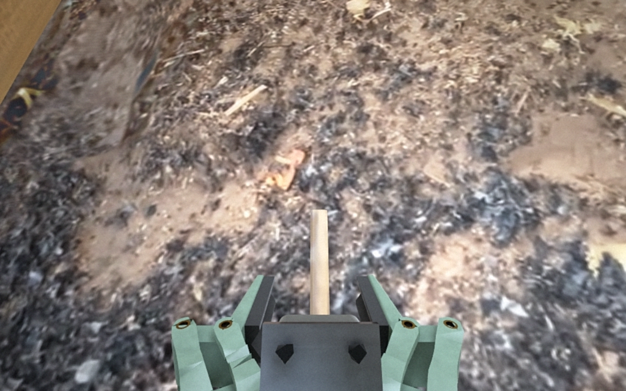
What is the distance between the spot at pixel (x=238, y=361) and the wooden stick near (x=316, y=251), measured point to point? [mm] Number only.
118
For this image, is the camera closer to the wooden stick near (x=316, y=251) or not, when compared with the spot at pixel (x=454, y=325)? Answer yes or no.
no
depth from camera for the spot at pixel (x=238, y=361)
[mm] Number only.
94
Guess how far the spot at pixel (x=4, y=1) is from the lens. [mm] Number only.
270
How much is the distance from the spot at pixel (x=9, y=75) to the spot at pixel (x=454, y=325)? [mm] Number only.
477
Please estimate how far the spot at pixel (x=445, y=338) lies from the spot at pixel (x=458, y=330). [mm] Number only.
9
